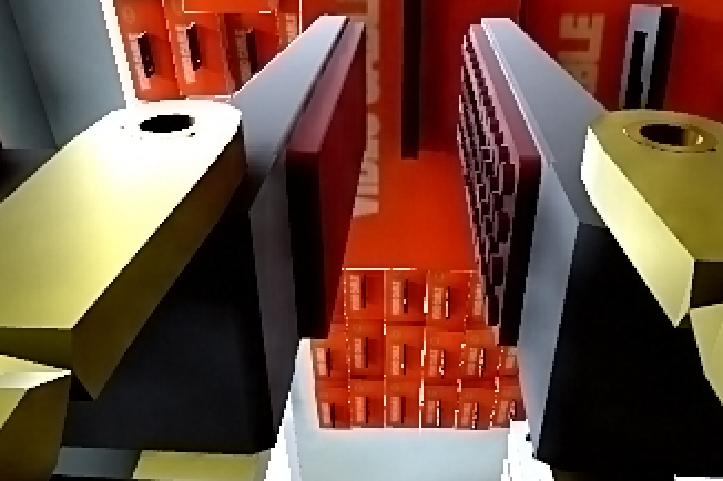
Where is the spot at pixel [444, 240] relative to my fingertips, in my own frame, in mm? Right: 8 mm, then down: 41 mm, then forward: 17 mm
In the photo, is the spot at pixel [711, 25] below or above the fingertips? Above
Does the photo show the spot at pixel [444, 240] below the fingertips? Yes
